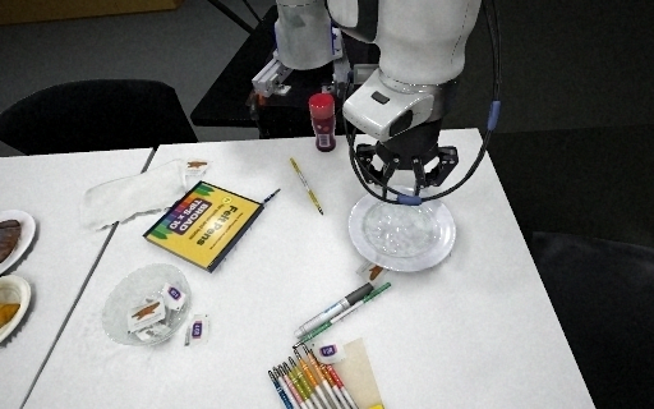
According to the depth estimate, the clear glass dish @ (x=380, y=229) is 21.6in from the camera.
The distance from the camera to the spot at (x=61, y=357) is 19.1in.
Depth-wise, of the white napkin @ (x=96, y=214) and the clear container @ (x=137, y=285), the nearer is the clear container.
